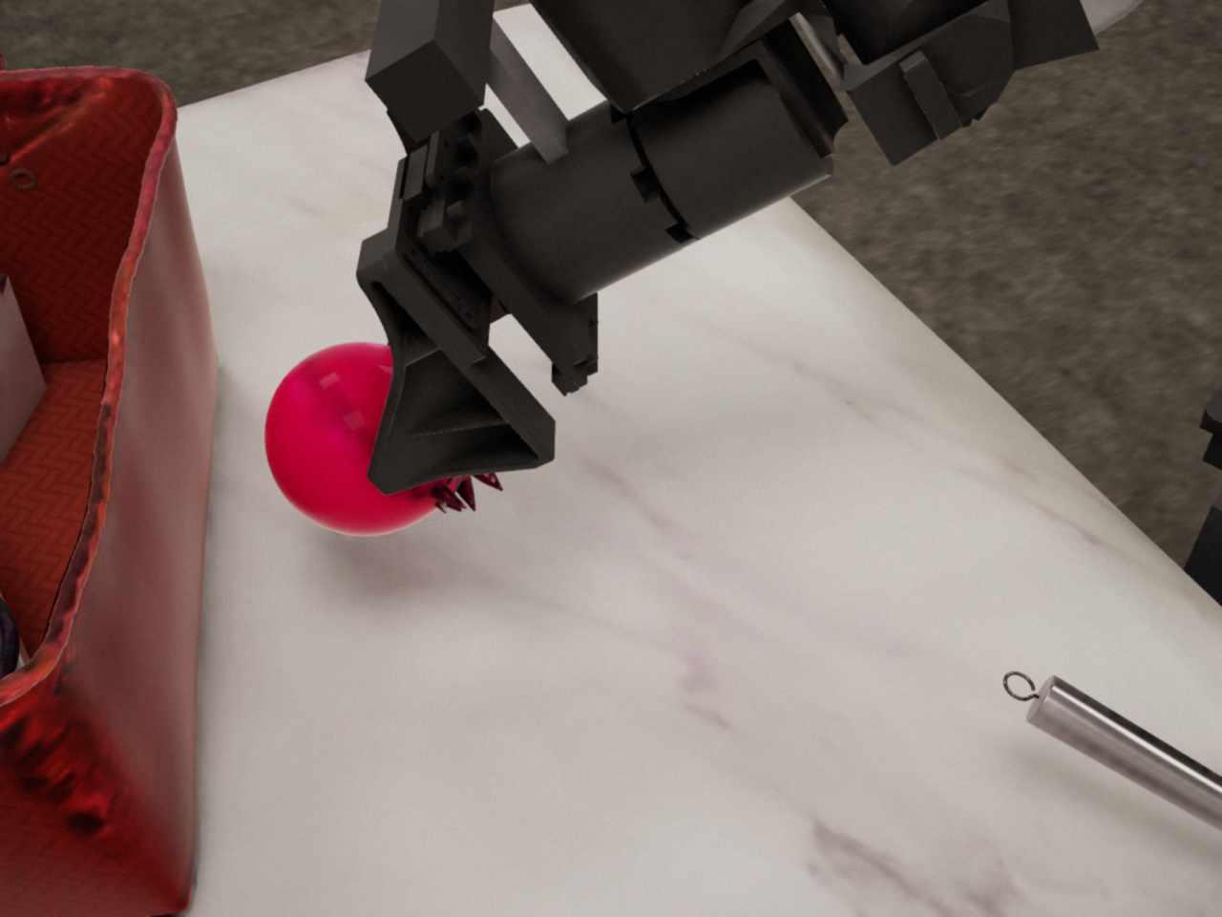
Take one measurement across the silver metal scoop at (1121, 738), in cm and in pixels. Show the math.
Actual size ≈ 1.9 cm
Edge pixels: (1105, 766), (1131, 722)
Size in pixels = √((1131 - 1105)² + (766 - 722)²) = 51 px
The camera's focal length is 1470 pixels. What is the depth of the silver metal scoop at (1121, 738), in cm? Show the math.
Distance from the camera = focal length × actual size / size in pixels = 1470 × 1.9 / 51 = 54.8 cm
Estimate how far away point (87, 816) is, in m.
0.501
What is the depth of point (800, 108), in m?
0.464
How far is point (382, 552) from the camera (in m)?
0.702
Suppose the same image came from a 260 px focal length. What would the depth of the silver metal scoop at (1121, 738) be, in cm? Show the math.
Distance from the camera = focal length × actual size / size in pixels = 260 × 1.9 / 51 = 9.7 cm
